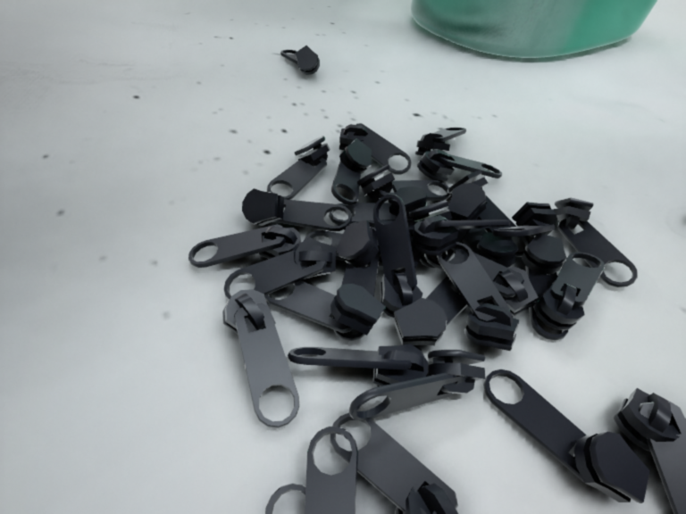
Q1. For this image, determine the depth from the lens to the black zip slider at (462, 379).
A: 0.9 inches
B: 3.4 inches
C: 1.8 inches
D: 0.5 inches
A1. B

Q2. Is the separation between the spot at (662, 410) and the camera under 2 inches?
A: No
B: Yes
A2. A

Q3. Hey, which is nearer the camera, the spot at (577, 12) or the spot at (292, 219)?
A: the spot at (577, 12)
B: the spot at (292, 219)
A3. B

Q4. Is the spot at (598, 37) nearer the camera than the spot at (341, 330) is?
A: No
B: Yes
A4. A

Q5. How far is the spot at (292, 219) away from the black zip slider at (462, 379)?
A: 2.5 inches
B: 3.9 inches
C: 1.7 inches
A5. A

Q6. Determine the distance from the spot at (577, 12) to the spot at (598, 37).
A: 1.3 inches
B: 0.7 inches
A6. A

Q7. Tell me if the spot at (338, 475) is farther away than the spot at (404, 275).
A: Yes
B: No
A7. B

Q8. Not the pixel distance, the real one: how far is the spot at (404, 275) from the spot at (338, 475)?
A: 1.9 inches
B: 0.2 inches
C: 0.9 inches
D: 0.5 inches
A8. A

